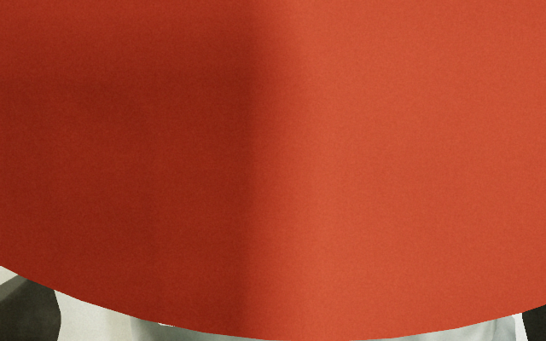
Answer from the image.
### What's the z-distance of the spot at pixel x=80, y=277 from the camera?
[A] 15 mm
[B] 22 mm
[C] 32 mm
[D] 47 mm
[D]

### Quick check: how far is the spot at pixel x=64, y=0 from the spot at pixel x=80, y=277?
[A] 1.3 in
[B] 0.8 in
[B]

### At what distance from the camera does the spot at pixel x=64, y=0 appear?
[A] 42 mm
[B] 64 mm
[A]

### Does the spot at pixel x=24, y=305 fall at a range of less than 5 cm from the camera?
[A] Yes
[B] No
[B]

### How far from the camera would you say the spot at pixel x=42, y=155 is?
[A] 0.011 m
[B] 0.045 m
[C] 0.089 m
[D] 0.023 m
[B]

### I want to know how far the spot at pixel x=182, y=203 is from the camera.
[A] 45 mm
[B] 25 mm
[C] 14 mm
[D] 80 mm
[A]

